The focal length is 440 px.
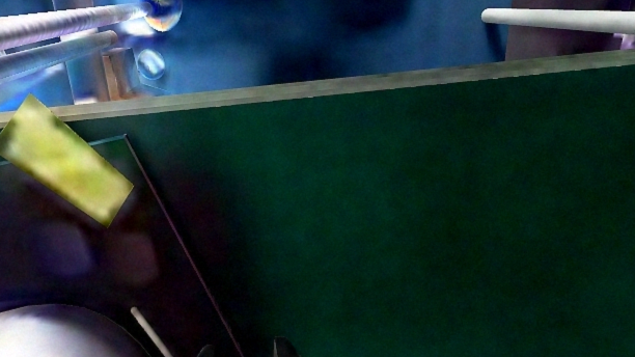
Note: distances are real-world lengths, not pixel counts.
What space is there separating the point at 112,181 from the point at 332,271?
0.072 m

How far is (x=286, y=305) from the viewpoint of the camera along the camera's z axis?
14.4 centimetres

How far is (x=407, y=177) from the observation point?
0.133 metres

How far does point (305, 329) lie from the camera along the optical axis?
0.488ft

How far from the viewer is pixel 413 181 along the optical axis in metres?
0.134

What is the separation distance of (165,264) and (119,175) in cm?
3.1

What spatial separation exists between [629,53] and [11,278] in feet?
0.613

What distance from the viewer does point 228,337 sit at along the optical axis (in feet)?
0.466

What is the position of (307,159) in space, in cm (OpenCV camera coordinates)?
(-0.3, -0.5, 12.6)

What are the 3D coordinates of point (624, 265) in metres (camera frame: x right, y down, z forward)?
(0.101, 0.029, 0.156)

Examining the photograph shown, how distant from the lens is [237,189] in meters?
0.127

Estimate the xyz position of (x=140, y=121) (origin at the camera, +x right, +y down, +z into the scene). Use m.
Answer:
(-0.048, -0.015, 0.115)

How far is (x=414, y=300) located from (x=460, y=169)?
0.047 m

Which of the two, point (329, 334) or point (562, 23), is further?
point (562, 23)

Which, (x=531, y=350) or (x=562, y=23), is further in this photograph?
(x=562, y=23)

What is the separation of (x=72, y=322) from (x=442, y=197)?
116mm

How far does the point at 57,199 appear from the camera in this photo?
117 mm

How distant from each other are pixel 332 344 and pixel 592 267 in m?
0.090

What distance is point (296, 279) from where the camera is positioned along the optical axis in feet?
0.462

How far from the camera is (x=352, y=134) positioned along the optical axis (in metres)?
0.125
